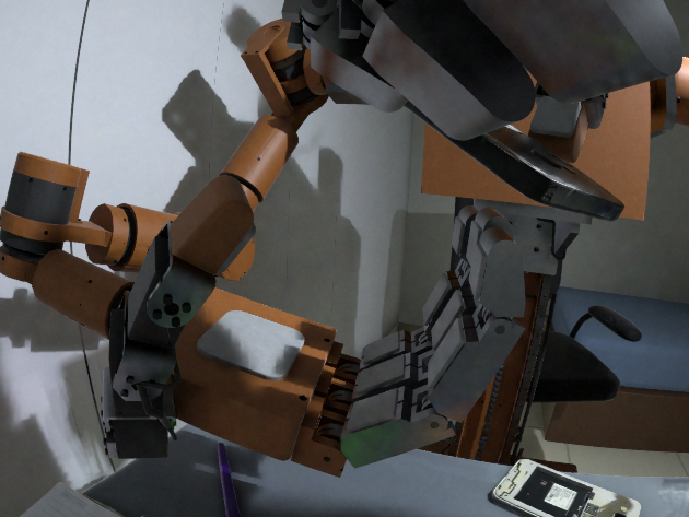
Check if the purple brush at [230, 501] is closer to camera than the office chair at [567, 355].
yes
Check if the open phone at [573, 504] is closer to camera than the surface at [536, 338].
yes
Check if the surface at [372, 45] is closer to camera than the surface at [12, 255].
yes
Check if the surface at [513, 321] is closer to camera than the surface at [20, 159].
yes
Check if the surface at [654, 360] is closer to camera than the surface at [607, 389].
no
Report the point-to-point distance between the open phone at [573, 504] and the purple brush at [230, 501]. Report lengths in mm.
around 310 mm
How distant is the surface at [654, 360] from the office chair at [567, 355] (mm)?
around 590 mm
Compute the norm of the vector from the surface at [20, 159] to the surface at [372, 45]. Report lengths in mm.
around 320 mm
